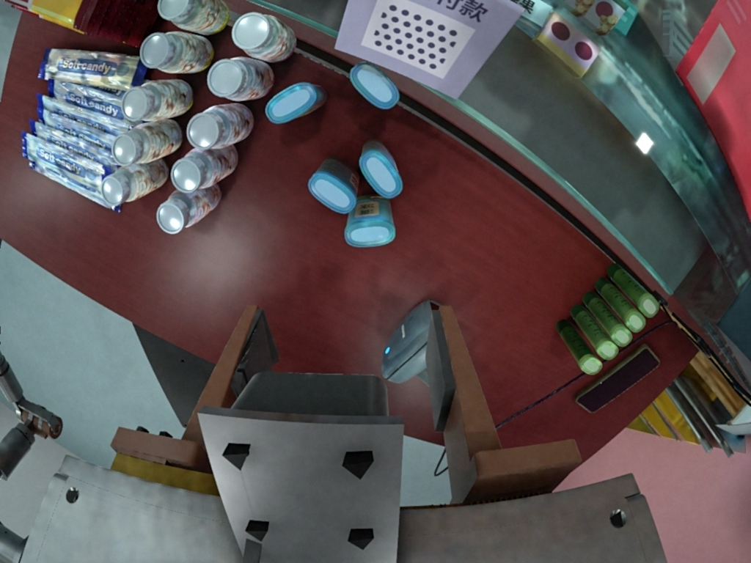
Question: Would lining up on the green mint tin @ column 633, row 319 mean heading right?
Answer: Yes.

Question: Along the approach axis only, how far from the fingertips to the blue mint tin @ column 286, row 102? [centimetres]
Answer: 16.2cm.

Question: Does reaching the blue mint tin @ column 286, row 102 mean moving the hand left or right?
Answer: Left.

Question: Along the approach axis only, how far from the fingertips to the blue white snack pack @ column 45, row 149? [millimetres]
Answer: 216mm.

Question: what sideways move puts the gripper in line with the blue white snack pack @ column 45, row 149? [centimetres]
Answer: 38.0cm left.

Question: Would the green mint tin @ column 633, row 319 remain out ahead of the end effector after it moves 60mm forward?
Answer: Yes.

